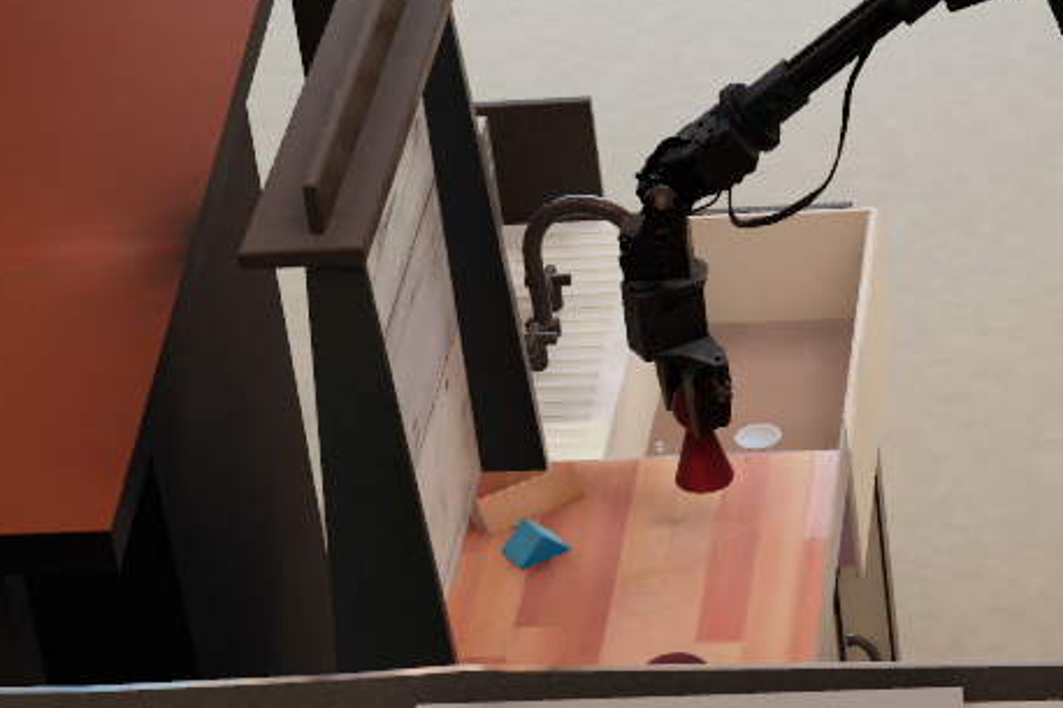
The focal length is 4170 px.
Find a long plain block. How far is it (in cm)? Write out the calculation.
Position in the image: (551, 486)
Edges: (475, 522), (579, 480)
Span in the image = √((579 - 475)² + (522 - 480)²) = 112 px
Actual span ≈ 7.7 cm
Distance from the camera = focal length × actual span / span in the image = 4170 × 7.7 / 112 = 286.7 cm
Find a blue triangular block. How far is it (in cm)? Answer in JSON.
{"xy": [534, 546], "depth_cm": 272.9}
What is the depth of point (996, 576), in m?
3.62
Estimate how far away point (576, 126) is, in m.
3.10
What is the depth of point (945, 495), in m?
3.74
